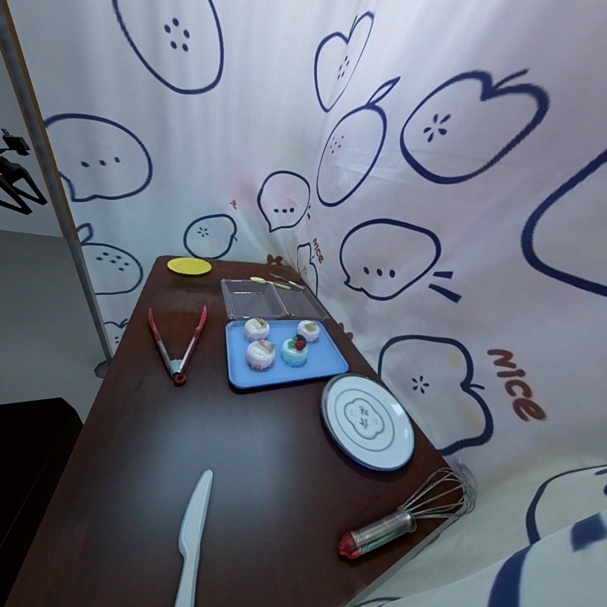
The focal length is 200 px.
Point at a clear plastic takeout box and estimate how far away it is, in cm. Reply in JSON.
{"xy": [300, 300], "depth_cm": 80.3}
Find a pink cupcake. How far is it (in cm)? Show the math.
Position in the image: (261, 360)
Edge pixels: (259, 369), (261, 339)
Apparent size = √((261 − 259)² + (369 − 339)²) = 30 px
Physical size ≈ 6.9 cm
Distance = focal length × physical size / apparent size = 200 × 6.9 / 30 = 46.0 cm
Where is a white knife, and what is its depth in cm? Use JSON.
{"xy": [190, 518], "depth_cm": 26.4}
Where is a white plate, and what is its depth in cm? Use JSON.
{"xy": [368, 409], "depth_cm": 46.4}
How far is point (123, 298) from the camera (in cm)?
90.7
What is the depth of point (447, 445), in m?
0.419
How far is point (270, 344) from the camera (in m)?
0.504
